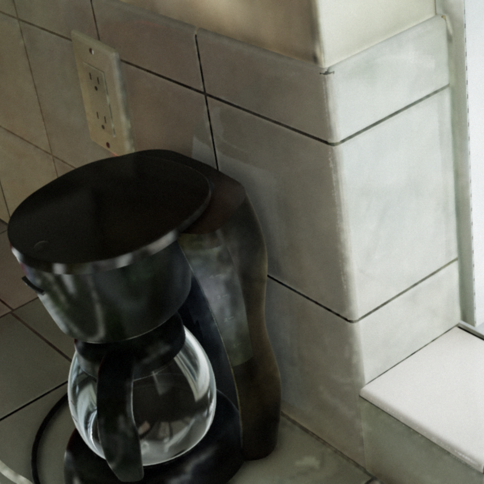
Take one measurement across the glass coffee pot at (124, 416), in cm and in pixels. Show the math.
Real size ≈ 12.0 cm
Opposite edges: (73, 418), (215, 380)
Size in the image = √((215 − 73)² + (418 − 380)²) = 147 px
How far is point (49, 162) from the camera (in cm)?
121.9
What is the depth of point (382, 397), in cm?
89.0
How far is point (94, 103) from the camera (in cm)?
105.0
